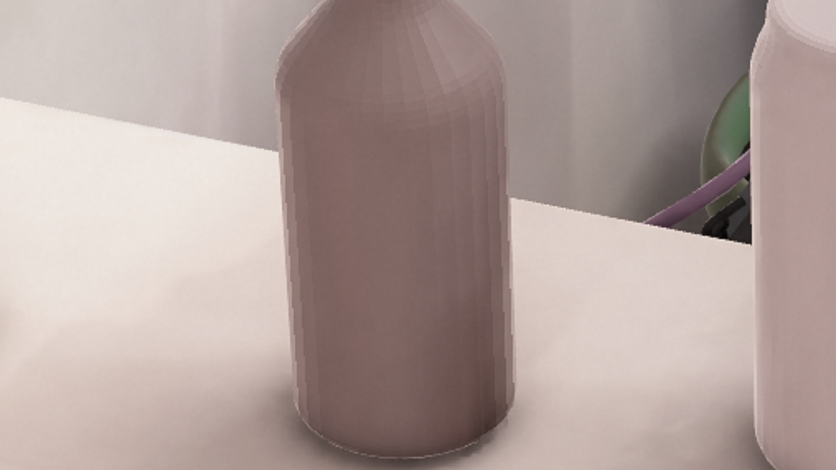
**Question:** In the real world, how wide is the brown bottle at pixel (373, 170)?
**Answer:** Approximately 0.07 m.

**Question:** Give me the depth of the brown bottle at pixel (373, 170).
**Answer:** Approximately 1.38 m.

